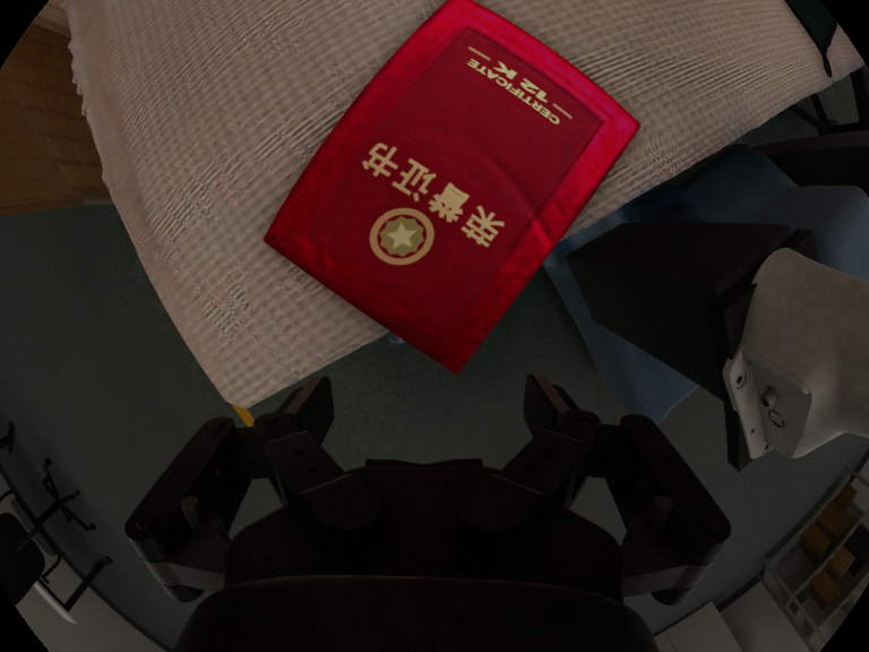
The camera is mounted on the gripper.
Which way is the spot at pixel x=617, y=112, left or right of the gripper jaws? In this image, the spot at pixel x=617, y=112 sits on the gripper's right.
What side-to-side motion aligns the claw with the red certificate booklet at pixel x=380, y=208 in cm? To line the gripper up with the red certificate booklet, it needs to move 2.9 cm to the left.
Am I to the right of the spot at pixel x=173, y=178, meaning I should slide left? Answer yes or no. Yes
